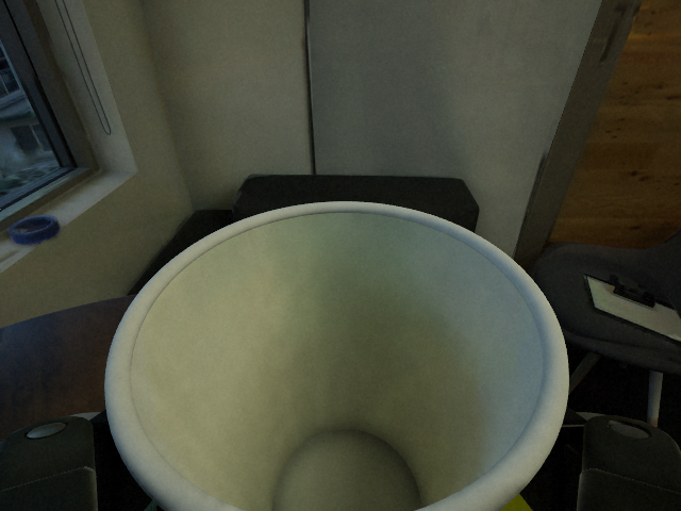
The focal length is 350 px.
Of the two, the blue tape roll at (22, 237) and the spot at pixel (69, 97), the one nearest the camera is the blue tape roll at (22, 237).
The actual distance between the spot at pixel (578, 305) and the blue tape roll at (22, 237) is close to 164.6 centimetres.
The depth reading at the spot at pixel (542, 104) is 132.8 centimetres.
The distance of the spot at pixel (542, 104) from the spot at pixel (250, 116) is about 112.1 centimetres.
